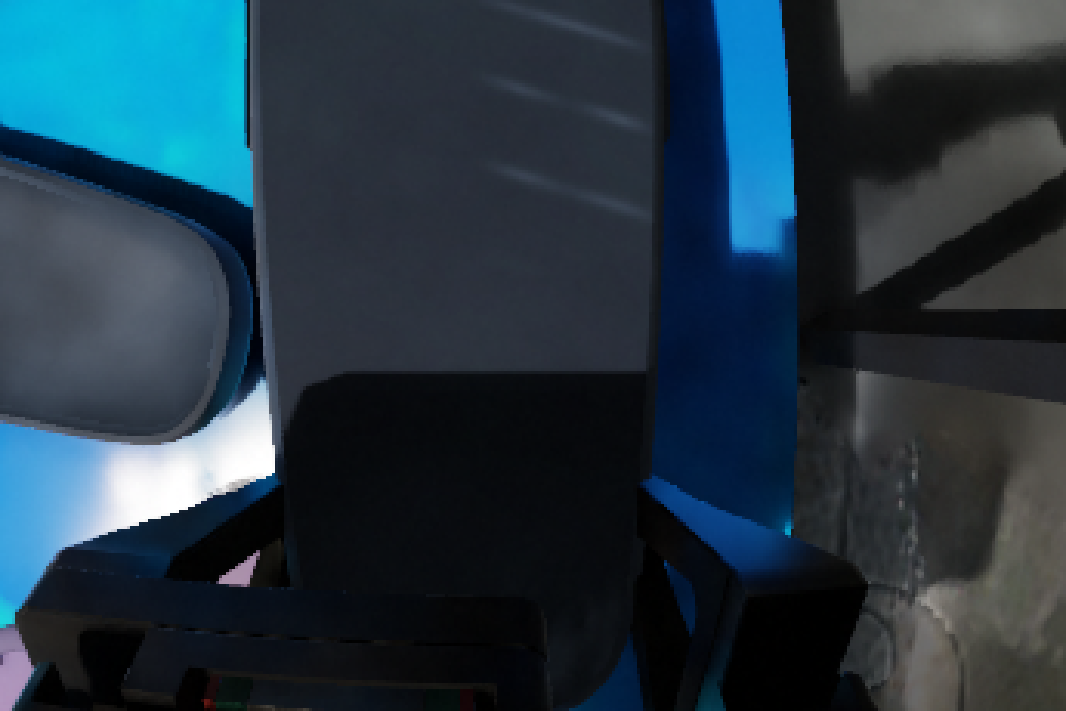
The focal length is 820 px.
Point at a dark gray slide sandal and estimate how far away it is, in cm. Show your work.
Pixel: (452, 465)
Opposite edges: (257, 233), (664, 233)
Size in the image = 664 - 257 = 407 px
Real size ≈ 8.4 cm
Distance = focal length × real size / size in the image = 820 × 8.4 / 407 = 16.9 cm
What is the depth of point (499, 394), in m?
0.159
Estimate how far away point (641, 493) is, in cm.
15.1
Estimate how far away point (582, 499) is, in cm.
15.5
